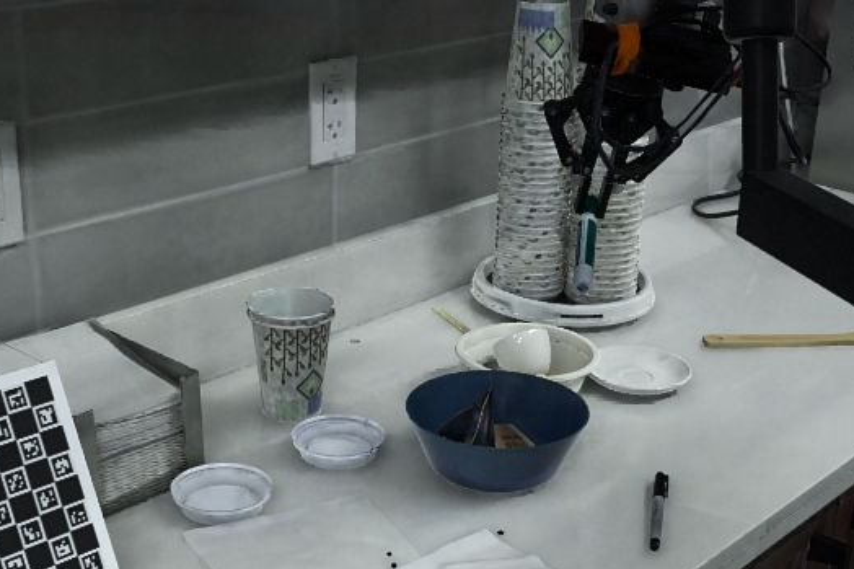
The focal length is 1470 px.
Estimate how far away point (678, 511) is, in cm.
138.0
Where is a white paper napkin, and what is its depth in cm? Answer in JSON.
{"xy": [325, 556], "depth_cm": 127.0}
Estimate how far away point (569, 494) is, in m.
1.398
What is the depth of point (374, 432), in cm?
146.7
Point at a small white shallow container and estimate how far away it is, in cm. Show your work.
Position in the image: (225, 483)
Edge pixels: (171, 494), (270, 494)
Size in pixels = 270 - 171 = 99 px
Actual size ≈ 8.9 cm
Depth = focal length · actual size / size in pixels = 1470 · 8.9 / 99 = 132.2 cm
